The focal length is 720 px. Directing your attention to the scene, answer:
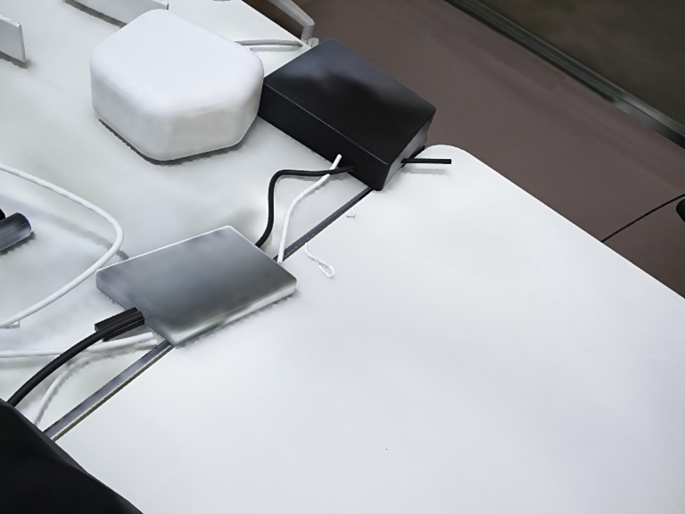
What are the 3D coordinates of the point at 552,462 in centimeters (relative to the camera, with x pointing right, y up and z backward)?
(15.5, -15.2, -53.5)

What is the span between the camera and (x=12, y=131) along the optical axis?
0.626 meters

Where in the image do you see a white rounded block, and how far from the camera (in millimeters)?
(153,61), 617 millimeters

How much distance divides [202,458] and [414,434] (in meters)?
0.152

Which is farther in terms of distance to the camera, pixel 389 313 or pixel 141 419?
pixel 389 313

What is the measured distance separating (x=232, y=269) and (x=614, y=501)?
32.9 centimetres

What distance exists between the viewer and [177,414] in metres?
0.495

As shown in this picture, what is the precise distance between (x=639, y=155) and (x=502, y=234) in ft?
5.171

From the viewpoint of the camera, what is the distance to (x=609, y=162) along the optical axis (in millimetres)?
2013

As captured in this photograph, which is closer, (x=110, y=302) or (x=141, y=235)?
(x=110, y=302)

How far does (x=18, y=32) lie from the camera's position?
645mm

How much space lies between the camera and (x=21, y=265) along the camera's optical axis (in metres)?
0.543

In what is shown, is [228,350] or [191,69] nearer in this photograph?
[228,350]

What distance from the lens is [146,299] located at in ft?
1.701

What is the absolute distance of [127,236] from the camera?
0.582 meters

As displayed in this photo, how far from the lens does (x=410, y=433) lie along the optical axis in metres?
0.525

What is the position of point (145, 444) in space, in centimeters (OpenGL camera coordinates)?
(-12.9, -12.4, -47.7)

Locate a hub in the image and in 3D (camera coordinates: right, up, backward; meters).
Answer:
(185, 286), at (-0.115, -0.022, -0.533)

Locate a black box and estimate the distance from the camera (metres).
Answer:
[367,119], 0.679 metres

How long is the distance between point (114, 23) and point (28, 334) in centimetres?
38.4

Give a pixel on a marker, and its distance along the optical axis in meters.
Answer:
(21,227), 0.543 meters
